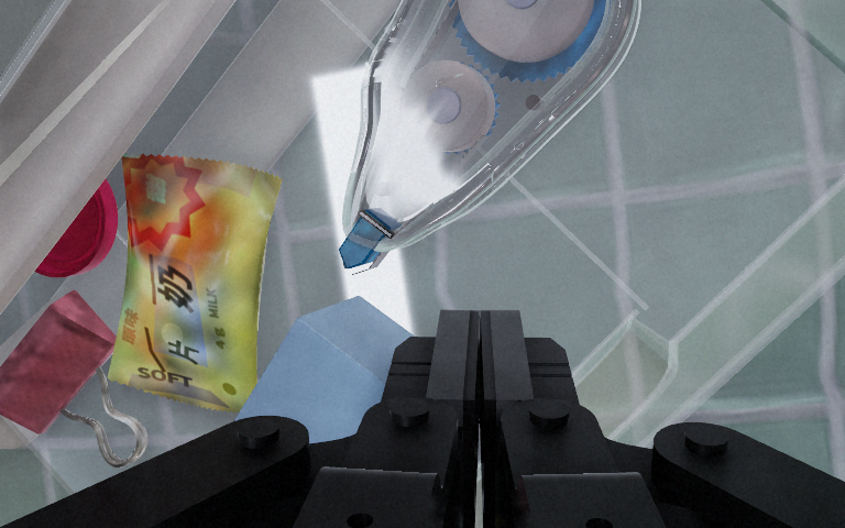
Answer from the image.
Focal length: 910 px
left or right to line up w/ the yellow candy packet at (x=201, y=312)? Left.
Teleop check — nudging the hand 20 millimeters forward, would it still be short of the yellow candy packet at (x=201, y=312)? Yes.
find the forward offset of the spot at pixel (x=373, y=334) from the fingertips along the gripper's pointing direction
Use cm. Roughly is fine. 3 centimeters.
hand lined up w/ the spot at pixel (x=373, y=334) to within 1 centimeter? No.
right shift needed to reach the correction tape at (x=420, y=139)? No.
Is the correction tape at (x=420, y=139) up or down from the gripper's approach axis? Up.
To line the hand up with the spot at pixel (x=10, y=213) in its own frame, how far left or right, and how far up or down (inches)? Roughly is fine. Left 3 inches and up 1 inch.
